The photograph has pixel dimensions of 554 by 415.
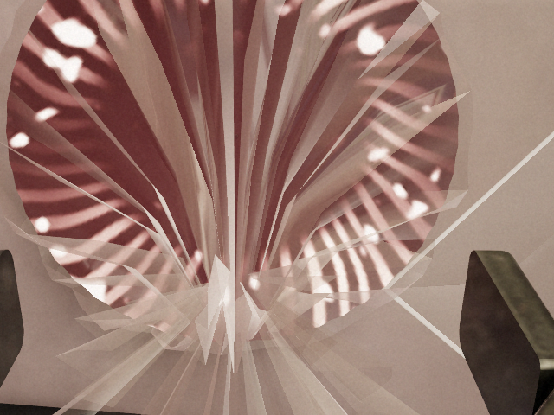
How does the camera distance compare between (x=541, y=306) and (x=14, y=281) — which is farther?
(x=14, y=281)

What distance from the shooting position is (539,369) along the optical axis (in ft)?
0.313

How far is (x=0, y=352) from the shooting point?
0.401 feet

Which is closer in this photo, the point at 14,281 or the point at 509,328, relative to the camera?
the point at 509,328

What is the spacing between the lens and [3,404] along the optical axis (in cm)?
33.1

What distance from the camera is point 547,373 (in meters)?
0.095

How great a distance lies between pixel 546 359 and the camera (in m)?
0.096

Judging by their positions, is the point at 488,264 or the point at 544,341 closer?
the point at 544,341

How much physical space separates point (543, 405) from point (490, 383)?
0.035 m

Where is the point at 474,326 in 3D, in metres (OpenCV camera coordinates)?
(0.037, 0.022, 0.126)

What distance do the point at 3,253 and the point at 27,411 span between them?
0.234 m

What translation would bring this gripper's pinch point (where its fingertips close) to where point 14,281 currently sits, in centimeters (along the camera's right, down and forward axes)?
(-4.3, 0.3, -1.5)

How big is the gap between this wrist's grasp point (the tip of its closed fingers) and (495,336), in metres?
0.054

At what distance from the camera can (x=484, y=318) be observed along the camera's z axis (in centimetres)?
12.1

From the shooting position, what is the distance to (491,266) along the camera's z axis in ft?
0.396

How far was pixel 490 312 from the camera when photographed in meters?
0.117

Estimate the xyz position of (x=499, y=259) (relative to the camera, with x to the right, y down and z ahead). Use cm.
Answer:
(4.0, 0.9, 12.3)

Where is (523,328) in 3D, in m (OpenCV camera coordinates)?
(0.037, 0.018, 0.102)

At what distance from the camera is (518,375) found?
0.340ft

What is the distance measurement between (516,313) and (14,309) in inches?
3.58

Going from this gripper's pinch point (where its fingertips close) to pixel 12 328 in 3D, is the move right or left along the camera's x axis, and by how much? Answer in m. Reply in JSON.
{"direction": "left", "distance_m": 0.043}
